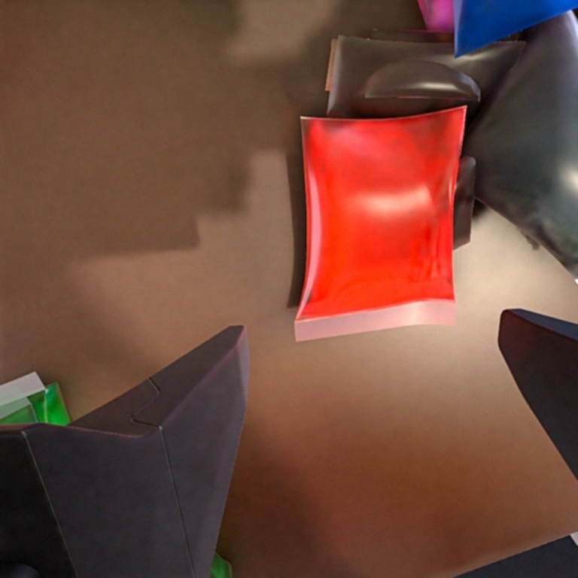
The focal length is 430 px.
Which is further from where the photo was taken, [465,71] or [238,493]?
[238,493]

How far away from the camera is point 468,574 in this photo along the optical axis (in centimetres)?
29.0

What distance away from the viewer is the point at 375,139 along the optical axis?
12.5 centimetres

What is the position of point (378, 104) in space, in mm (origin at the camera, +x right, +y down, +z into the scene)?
(26, -54, 125)

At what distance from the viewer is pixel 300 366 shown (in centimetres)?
17.1

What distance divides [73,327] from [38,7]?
10.5 centimetres

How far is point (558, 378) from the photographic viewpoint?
0.276 feet

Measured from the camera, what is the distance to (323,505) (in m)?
0.200

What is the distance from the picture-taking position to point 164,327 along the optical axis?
0.165 m

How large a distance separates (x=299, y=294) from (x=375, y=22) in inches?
3.52

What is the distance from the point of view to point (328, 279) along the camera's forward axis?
5.57 inches

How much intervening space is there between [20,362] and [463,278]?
17.4 cm

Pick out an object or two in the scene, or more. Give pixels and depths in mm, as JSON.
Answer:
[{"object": "red bag", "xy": [376, 205], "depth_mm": 126}]

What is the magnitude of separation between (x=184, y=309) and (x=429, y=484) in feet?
0.443

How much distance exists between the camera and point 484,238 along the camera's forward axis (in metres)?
0.150

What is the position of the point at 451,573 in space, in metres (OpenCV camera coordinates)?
(0.082, 0.144, 0.217)

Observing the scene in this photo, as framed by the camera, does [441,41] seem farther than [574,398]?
Yes

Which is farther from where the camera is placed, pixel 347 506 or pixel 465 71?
pixel 347 506
